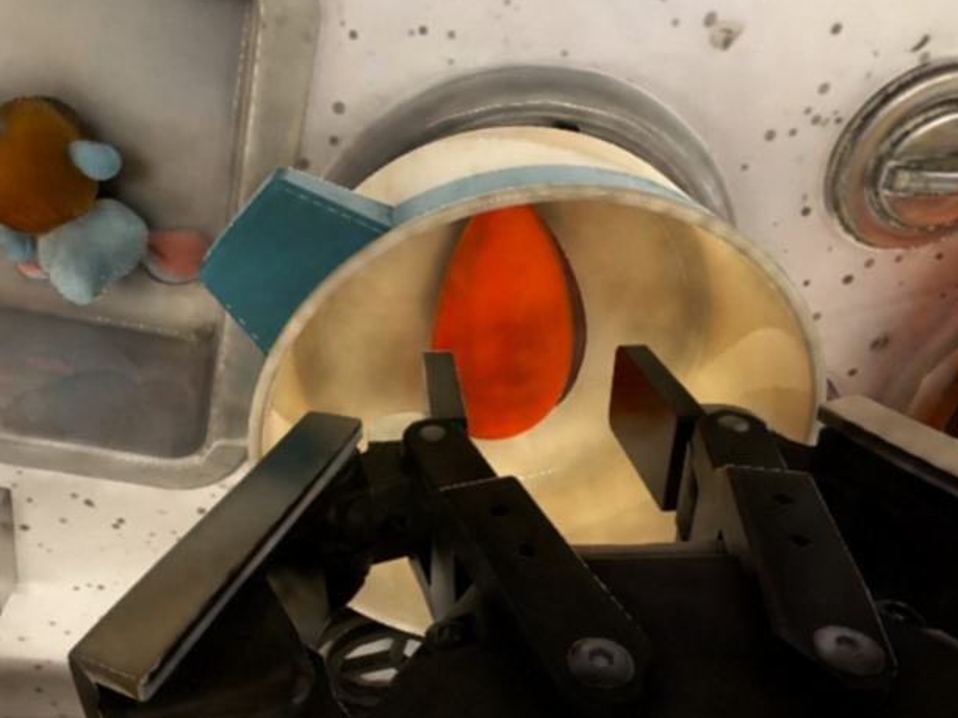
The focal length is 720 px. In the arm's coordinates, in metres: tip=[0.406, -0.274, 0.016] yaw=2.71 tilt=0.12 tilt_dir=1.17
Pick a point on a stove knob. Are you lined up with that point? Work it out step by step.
Stove knob: pixel (922, 185)
Where the gripper would land: (519, 345)
Gap right in the picture ≈ 0.108 m
Gap up in the picture ≈ 0.032 m
Picture right, in the arm's axes = (cos(yaw), sin(yaw)) = (cos(2.71), sin(2.71)) = (-0.908, 0.418)
Picture up, in the arm's axes = (-sin(yaw), cos(yaw)) = (-0.418, -0.908)
Move = gap right × picture right + gap up × picture up = 0.108 × (-0.908, 0.418) + 0.032 × (-0.418, -0.908) = (-0.111, 0.016) m
Goal = tip + move = (0.406, -0.274) + (-0.111, 0.016) = (0.295, -0.258) m
Distance to move = √((-0.111)² + 0.016²) = 0.112 m
Lined up (within 0.02 m)? 0.112 ≥ 0.02, so no
